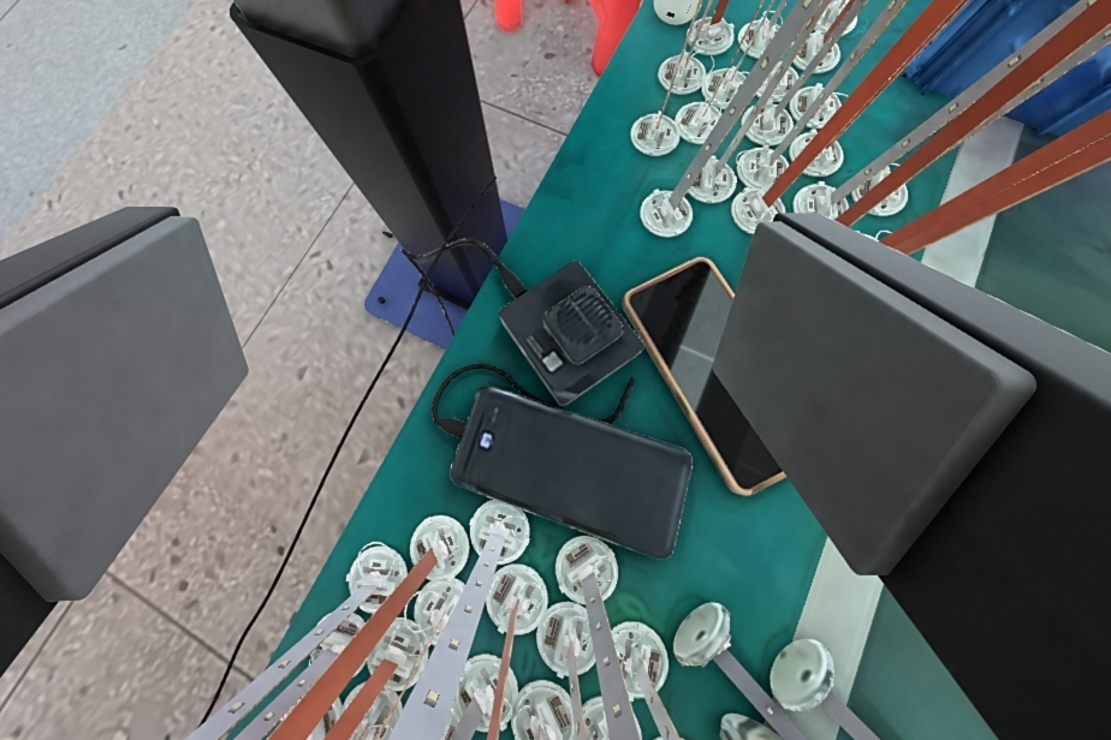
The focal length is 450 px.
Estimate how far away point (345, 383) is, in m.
1.11
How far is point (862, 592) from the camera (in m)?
0.30
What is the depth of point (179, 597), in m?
1.01
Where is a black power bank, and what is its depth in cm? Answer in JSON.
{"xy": [587, 477], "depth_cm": 31.0}
